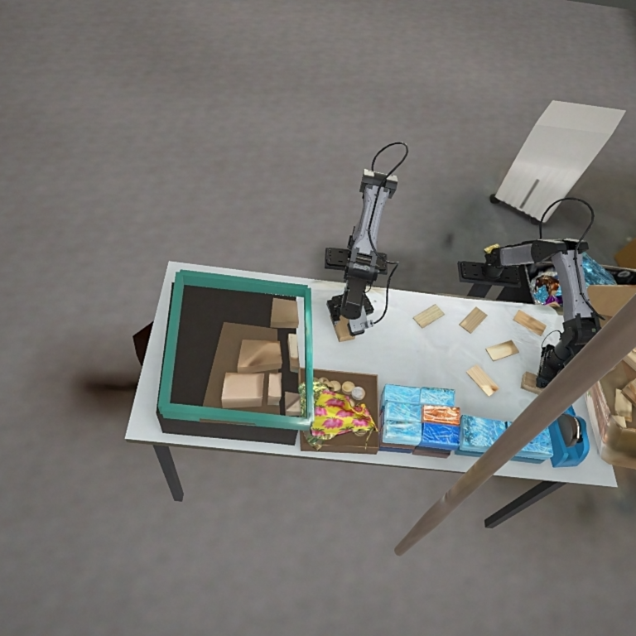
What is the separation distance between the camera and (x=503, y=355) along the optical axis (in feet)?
5.776

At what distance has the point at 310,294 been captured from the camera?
1585 millimetres

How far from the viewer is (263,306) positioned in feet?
5.255

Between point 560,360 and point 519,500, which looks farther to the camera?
point 519,500

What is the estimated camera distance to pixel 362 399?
162.9 centimetres

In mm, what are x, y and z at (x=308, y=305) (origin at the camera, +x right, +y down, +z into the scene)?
(-26, -36, 1564)

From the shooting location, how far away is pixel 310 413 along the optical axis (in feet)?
4.561

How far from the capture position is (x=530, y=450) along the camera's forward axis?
59.79 inches

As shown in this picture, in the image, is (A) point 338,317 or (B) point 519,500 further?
(B) point 519,500

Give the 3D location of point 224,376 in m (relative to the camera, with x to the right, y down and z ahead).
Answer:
(-0.238, 0.149, 1.443)

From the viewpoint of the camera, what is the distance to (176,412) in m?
1.355

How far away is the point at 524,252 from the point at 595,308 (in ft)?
1.295

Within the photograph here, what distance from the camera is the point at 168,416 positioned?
1380 mm

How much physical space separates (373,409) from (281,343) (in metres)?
0.331

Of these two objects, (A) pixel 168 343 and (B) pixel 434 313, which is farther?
(B) pixel 434 313

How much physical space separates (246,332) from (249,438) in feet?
0.930

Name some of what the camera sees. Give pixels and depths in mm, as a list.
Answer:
- blue wrapped block [430, 431]: 1486 mm
- thin wooden board [623, 406]: 1679 mm

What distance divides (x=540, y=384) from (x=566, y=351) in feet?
0.564
